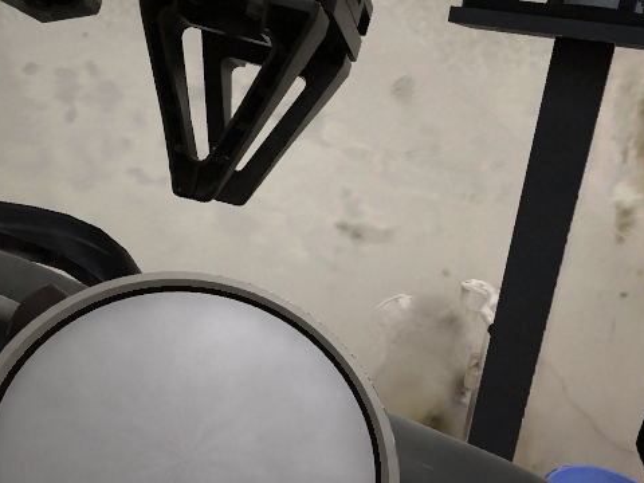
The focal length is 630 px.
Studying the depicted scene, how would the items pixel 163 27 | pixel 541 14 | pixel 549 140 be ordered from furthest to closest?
pixel 549 140 → pixel 541 14 → pixel 163 27

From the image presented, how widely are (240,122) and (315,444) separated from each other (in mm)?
110

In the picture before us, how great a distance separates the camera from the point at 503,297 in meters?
0.55

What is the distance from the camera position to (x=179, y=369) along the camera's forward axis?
0.594ft

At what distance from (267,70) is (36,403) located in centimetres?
12.1

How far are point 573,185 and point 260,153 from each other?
0.34m

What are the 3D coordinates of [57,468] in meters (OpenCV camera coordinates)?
(-0.069, 0.059, 0.168)

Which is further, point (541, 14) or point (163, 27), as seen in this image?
point (541, 14)

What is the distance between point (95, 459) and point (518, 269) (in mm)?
438

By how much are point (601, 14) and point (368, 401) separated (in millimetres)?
399

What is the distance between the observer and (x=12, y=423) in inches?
6.79

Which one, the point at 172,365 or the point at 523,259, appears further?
the point at 523,259

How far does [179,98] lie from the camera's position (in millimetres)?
218

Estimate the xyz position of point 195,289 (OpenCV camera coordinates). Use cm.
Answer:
(-3.8, 1.4, 19.1)

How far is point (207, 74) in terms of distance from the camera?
265mm

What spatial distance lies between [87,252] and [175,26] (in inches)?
9.63

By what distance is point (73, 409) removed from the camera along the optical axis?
17.5cm

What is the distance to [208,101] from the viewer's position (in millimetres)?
264

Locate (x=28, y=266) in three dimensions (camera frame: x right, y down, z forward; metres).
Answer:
(-0.165, 0.014, 0.366)

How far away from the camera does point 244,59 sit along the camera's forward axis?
26.2cm

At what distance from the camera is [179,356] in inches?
7.19

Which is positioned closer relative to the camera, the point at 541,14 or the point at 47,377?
the point at 47,377

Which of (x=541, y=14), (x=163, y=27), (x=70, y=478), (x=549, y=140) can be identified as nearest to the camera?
(x=70, y=478)
